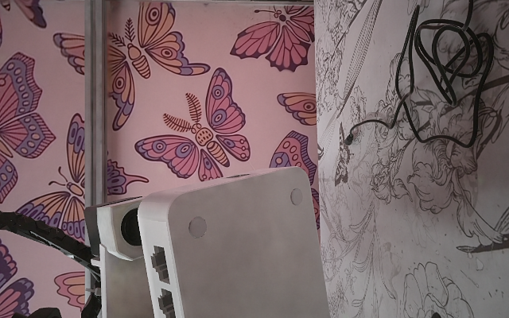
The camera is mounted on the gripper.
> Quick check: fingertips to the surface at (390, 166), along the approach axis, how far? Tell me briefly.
The surface at (390, 166): 25.1 cm.
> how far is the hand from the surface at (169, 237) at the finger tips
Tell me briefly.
3.7 cm in a straight line.
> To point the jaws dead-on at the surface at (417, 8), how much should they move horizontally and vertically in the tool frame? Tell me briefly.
11.6 cm right and 3.4 cm up.
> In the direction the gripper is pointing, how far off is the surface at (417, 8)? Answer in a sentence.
I'd say 25.3 cm.
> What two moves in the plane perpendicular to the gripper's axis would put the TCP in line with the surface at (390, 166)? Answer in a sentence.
Move 12.0 cm right and 10.5 cm down.
